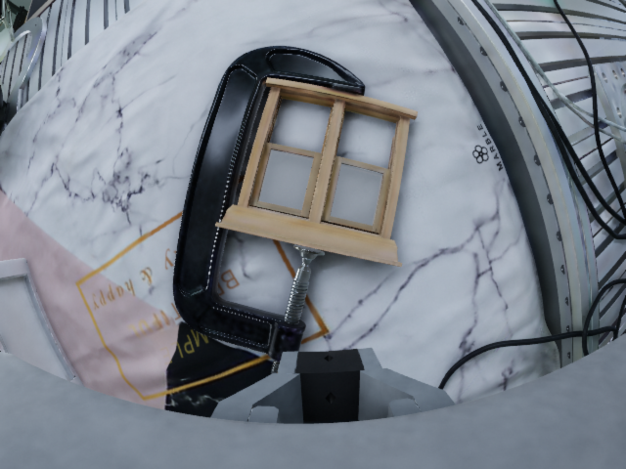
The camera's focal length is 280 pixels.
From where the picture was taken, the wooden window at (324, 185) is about 23.2cm away.
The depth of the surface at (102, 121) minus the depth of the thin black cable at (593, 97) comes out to 9.9cm.
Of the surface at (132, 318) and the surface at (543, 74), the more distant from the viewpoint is the surface at (132, 318).
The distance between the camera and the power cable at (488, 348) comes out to 23.1cm.
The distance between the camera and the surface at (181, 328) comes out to 25.5cm.
